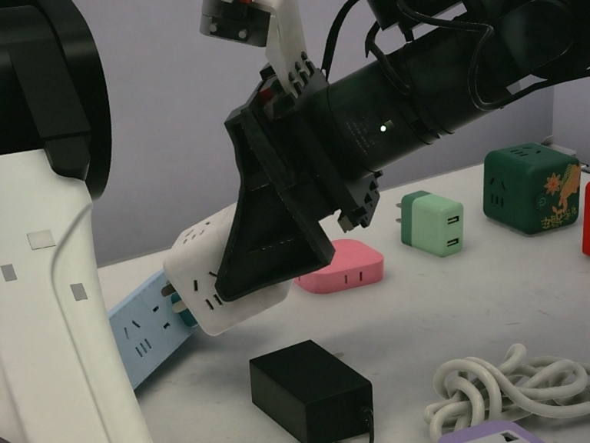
Operator: The black power adapter seen at (333,403) and the light green plug adapter seen at (428,211): distance? (in centimeters) Return JSON.
Robot: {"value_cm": 31.4}
Operator: Note to self: check how much farther the light green plug adapter seen at (428,211) is from the camera than the black power adapter seen at (333,403). (in centimeters) Return JSON.
Robot: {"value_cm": 28.2}
Operator: What's the depth to pixel (98,414)? (in centimeters) Return JSON.
Robot: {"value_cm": 36.7}
Operator: What's the camera depth reading for pixel (149,66)? (in centimeters) Return JSON.
Robot: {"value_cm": 115.0}
Operator: Distance of the dark green power adapter seen at (512,187) from the lens? (in centimeters) Return JSON.
Robot: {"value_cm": 116.5}
Operator: Could you estimate how far pixel (197,9) is from the camera? (in centimeters) Return JSON.
Robot: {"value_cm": 116.3}
